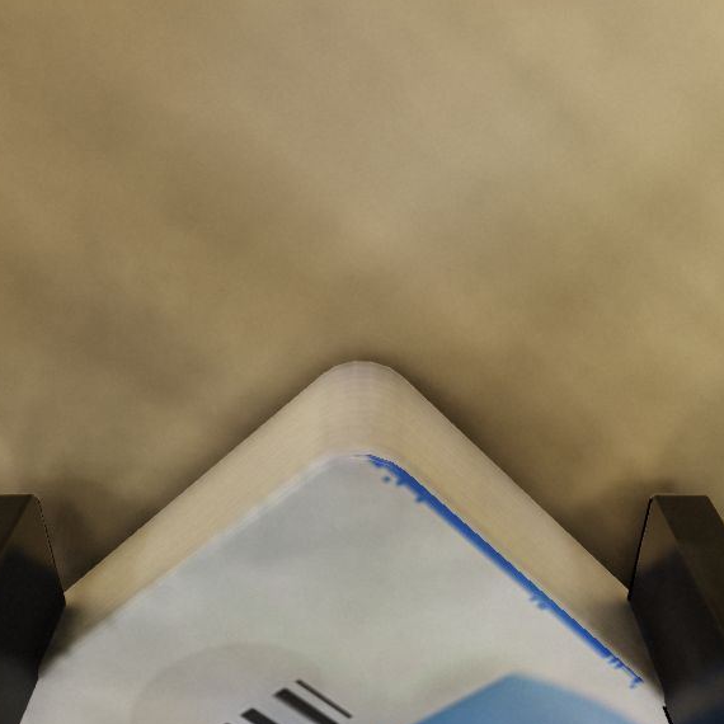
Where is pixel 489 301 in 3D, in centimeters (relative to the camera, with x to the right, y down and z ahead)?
(1.5, -0.7, 9.0)

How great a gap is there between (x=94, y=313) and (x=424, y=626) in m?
0.05

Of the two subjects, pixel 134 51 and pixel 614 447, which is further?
pixel 614 447

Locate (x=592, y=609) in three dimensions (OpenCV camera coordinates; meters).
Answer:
(0.028, 0.030, 0.092)

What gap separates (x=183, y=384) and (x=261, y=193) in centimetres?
2.6

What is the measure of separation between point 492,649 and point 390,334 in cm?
3.9

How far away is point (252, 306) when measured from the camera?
90mm

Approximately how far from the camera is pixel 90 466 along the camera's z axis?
0.10 metres

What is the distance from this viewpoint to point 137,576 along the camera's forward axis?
0.09m

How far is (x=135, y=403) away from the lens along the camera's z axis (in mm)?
97

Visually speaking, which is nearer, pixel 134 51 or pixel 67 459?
pixel 134 51

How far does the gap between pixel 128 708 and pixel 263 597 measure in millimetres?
28

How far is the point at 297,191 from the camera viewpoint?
8.4 cm

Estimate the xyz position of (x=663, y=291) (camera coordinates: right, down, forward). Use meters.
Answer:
(0.035, -0.008, 0.089)

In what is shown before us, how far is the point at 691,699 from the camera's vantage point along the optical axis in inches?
3.34

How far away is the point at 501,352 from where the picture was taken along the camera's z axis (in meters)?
0.09

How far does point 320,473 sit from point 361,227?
28mm

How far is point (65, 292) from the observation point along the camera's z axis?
90 mm

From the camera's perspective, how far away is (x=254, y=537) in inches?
3.24

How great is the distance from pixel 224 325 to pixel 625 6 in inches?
2.14
